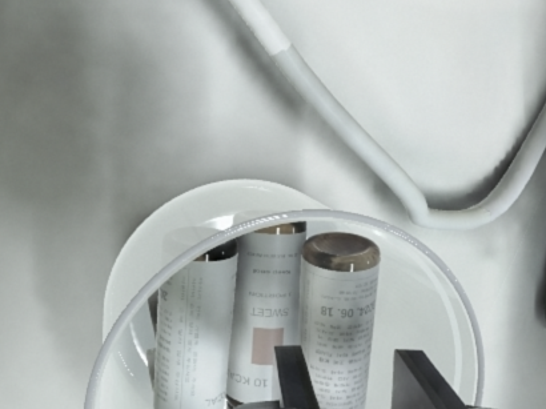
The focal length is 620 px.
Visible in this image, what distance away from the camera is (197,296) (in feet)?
0.599

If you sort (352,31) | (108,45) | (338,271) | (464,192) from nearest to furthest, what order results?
(338,271) → (108,45) → (352,31) → (464,192)

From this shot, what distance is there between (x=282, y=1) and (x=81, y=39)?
0.069m

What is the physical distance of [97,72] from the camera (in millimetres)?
204

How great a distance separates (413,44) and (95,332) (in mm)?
158

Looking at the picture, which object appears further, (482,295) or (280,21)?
(482,295)

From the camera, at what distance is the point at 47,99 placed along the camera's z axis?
0.202 meters

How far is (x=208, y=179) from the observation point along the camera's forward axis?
22.5cm

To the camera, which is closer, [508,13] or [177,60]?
[177,60]

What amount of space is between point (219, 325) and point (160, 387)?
0.029m

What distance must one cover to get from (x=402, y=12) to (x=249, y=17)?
71mm

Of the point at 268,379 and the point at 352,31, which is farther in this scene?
the point at 352,31

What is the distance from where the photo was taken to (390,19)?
228mm

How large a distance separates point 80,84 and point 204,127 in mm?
44

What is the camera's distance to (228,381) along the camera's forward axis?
0.658ft

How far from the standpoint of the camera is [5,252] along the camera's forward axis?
8.31 inches

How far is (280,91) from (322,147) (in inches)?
1.05

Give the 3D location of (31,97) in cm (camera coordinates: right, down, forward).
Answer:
(-7.9, -3.5, 20.0)

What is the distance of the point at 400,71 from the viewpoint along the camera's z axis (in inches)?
9.22

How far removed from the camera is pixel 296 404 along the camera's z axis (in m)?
0.131

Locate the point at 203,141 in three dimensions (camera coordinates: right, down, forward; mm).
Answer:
(-25, -22, 220)

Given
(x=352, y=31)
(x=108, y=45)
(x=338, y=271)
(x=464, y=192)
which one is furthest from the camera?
(x=464, y=192)

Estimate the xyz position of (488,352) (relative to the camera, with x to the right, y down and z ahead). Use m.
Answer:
(0.094, 0.065, 0.281)
